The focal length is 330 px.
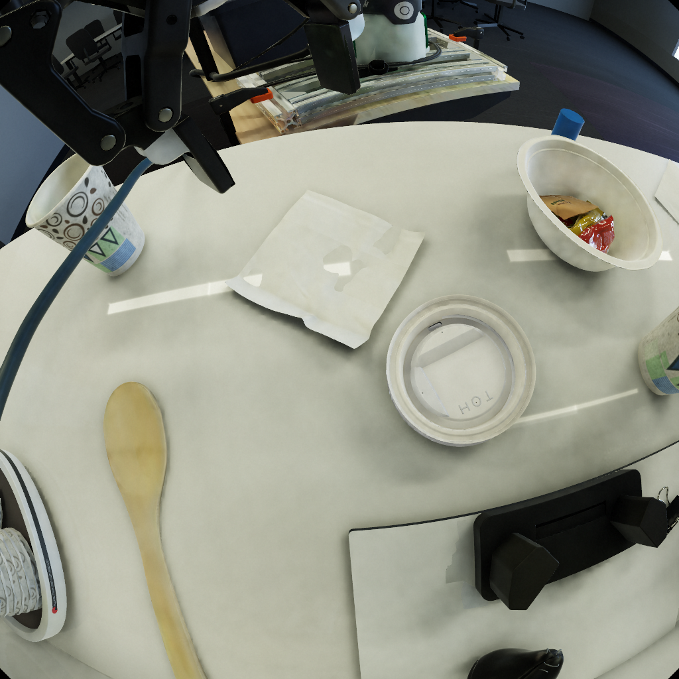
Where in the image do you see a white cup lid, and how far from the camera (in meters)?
[417,374], 0.200 meters

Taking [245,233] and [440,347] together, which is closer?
[440,347]

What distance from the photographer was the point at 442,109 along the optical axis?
505 millimetres

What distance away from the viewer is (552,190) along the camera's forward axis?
0.26 meters

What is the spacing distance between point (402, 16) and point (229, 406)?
1.931ft

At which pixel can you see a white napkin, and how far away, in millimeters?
(311, 221), 264 millimeters

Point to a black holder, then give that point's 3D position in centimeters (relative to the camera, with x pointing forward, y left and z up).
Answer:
(536, 526), at (15.6, -12.5, -11.9)

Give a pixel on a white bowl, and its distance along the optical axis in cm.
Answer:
(623,199), 21.1 cm

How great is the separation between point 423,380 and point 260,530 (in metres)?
0.15

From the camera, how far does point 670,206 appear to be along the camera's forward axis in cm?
24.5

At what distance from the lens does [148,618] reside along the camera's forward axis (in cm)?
16.3

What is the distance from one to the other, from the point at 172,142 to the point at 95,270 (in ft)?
0.98

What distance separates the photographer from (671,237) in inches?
9.14

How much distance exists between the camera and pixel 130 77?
2.62 inches

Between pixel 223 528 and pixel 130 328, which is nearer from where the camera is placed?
pixel 223 528

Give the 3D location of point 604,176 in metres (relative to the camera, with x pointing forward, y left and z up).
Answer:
(0.218, -0.263, 0.161)

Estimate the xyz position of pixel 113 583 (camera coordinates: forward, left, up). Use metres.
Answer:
(0.175, 0.194, -0.209)

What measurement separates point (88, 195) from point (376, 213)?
24.7cm

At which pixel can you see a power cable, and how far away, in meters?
[83,246], 0.148 meters

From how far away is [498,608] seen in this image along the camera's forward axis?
5.77 inches

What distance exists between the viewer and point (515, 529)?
0.15 meters

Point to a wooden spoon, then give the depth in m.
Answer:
(142, 472), 0.206 m
